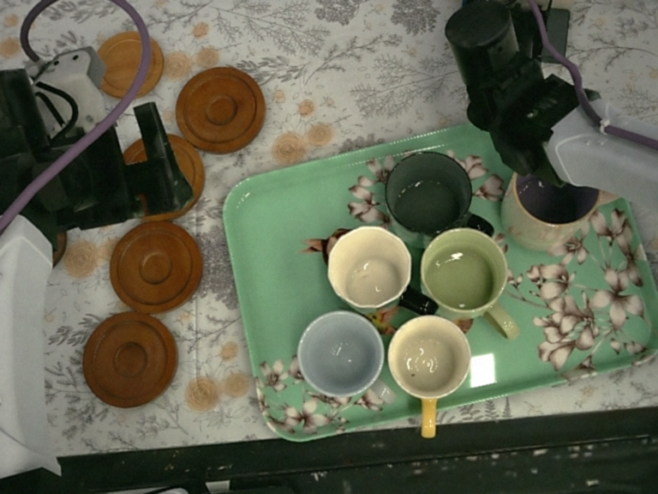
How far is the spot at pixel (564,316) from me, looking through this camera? 86.8 centimetres
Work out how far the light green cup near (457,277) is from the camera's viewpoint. 88.4 centimetres
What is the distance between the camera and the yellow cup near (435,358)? 86.6 centimetres
